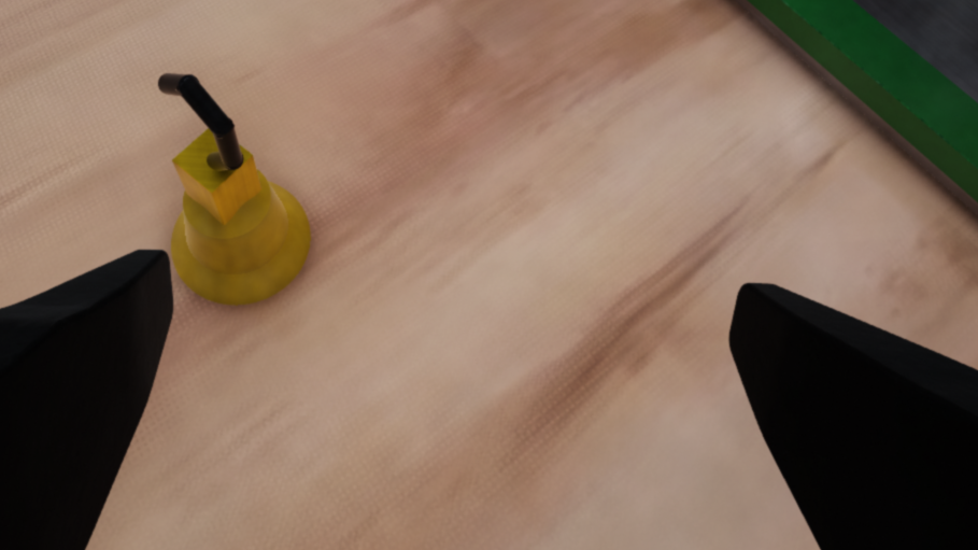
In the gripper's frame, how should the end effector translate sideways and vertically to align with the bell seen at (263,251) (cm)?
The gripper should go 4.2 centimetres to the left and 2.2 centimetres down.
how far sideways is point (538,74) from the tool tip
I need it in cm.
Best guess: 3.0 centimetres to the right.
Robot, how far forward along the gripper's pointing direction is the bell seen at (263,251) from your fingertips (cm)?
Roughly 6.5 centimetres.
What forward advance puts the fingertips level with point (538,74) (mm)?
Around 125 millimetres to go.
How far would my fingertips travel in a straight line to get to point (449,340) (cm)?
That's about 7.8 centimetres.
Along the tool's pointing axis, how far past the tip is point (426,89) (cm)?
11.9 centimetres or so.
